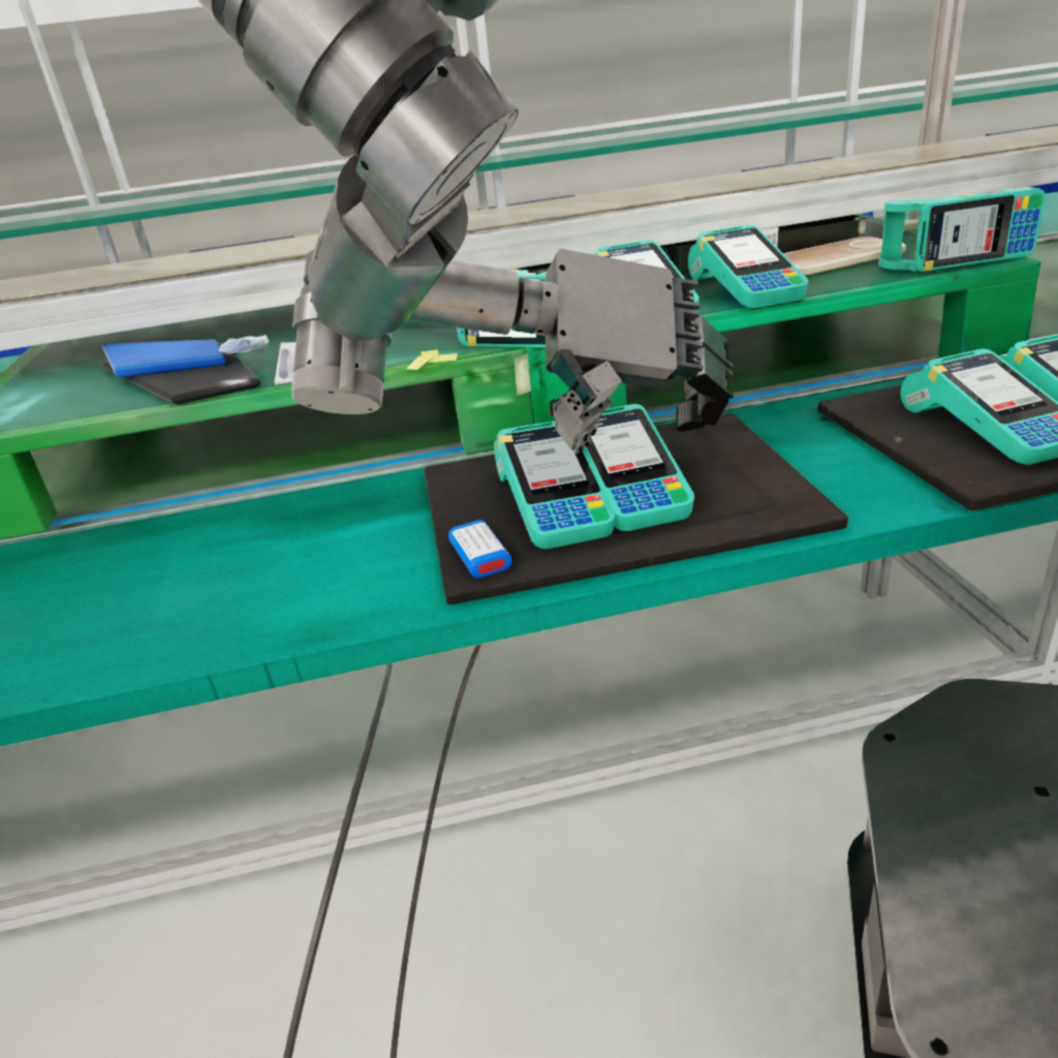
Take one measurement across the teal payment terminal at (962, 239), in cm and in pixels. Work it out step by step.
Actual span ≈ 7.9 cm
Edges: (958, 195), (965, 265)
Apparent span = √((965 - 958)² + (265 - 195)²) = 70 px
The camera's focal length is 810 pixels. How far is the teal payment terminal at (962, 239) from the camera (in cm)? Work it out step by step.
Depth = focal length × actual span / apparent span = 810 × 7.9 / 70 = 91.4 cm
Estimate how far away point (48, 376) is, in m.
0.963
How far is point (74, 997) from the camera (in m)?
1.159
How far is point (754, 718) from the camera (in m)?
1.240
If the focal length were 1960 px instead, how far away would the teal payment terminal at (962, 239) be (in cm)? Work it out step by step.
Depth = focal length × actual span / apparent span = 1960 × 7.9 / 70 = 221.2 cm
